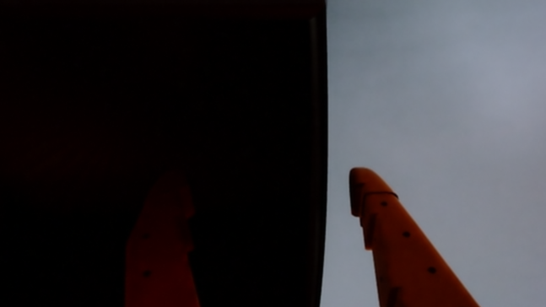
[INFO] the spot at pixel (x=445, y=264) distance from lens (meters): 0.096
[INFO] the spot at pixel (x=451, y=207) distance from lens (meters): 0.191
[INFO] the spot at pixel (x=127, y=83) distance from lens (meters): 0.149
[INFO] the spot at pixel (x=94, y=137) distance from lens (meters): 0.165
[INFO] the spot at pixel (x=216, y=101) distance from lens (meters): 0.153
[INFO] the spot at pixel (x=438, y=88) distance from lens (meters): 0.151
